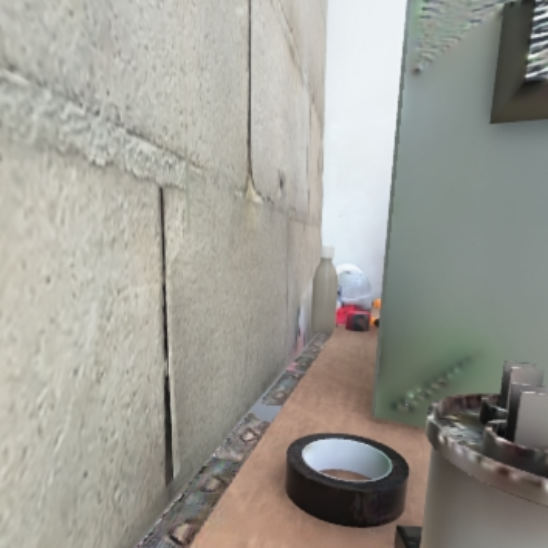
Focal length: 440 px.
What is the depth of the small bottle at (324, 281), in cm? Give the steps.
Actual span ≈ 12.2 cm
Opposite edges: (322, 332), (327, 244)
Span in the image = √((327 - 322)² + (332 - 244)²) = 88 px
Depth = focal length · actual span / span in the image = 440 · 12.2 / 88 = 61.0 cm
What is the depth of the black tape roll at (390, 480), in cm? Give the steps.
Actual span ≈ 5.8 cm
Opposite edges: (285, 480), (408, 480)
Span in the image = 408 - 285 = 123 px
Depth = focal length · actual span / span in the image = 440 · 5.8 / 123 = 20.7 cm
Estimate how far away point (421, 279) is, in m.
0.29
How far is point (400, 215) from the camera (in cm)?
29.4
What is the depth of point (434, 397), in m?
0.30
